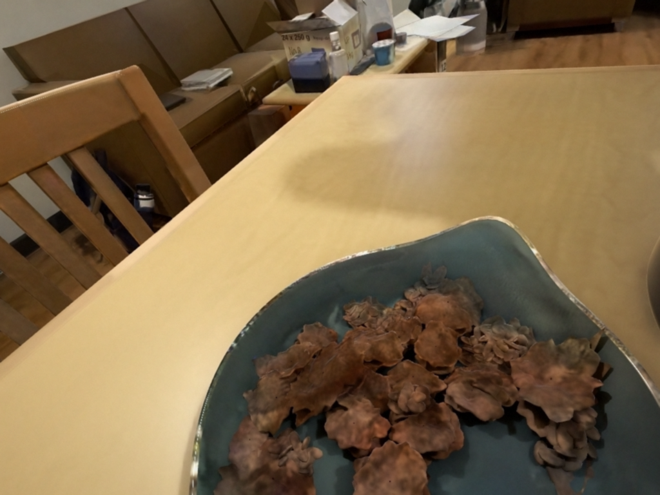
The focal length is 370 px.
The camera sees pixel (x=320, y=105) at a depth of 50.4 centimeters.
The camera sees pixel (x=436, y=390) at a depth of 16.7 centimeters.
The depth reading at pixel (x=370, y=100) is 47.9 centimeters.
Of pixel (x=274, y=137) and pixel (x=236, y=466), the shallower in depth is pixel (x=236, y=466).
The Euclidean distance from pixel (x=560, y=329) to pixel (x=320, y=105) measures 42.4 centimeters.
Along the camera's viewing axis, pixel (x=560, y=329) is 17.1 centimeters out.
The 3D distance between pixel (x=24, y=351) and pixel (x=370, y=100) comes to 43.9 centimeters.
